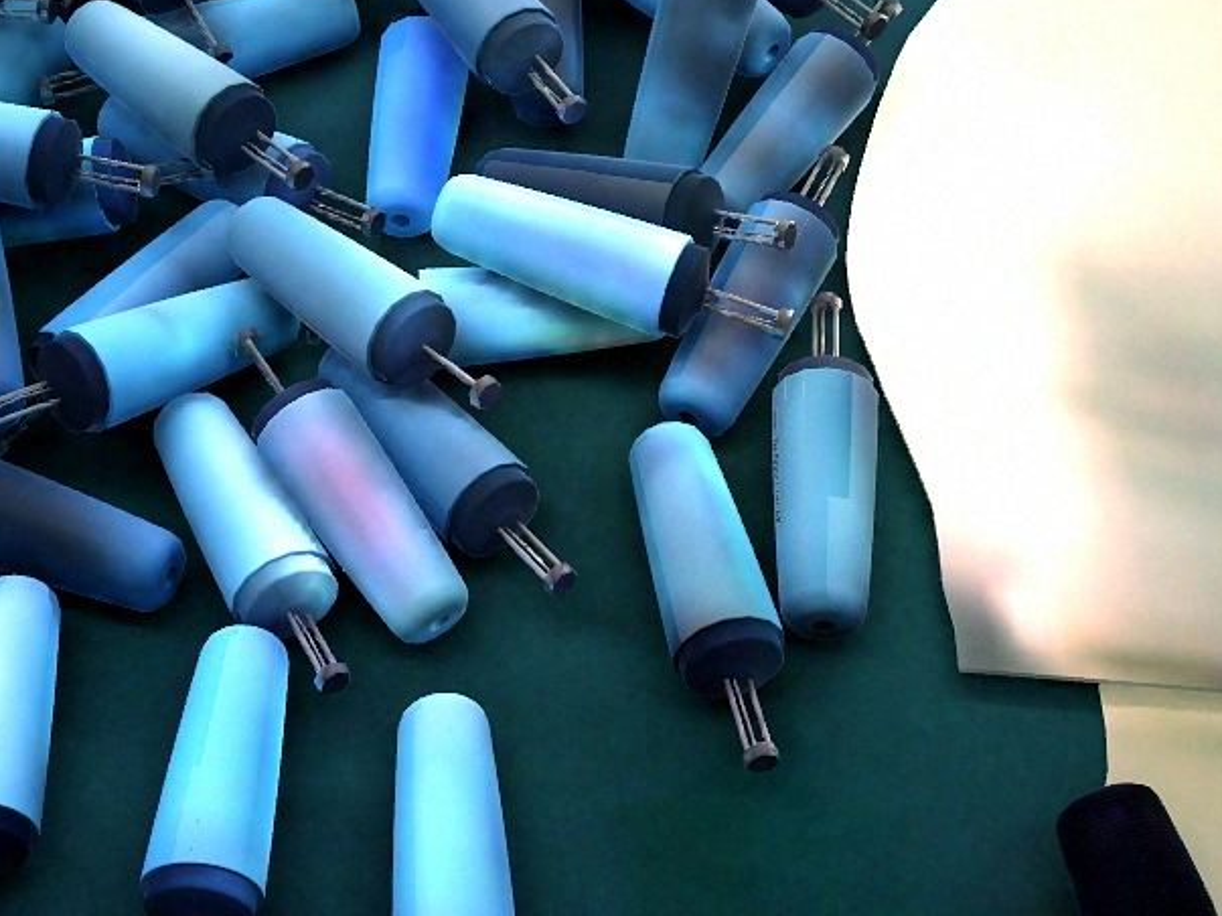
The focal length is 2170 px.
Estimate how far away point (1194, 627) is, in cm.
68.4
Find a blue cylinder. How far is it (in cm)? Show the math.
Position in the image: (349, 479)
Opposite edges: (300, 511), (383, 452)
Size in the image = √((383 − 300)² + (511 − 452)²) = 102 px
Actual size ≈ 3.3 cm
Depth = focal length × actual size / size in the image = 2170 × 3.3 / 102 = 70.2 cm
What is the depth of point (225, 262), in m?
0.783
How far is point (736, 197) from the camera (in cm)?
78.2
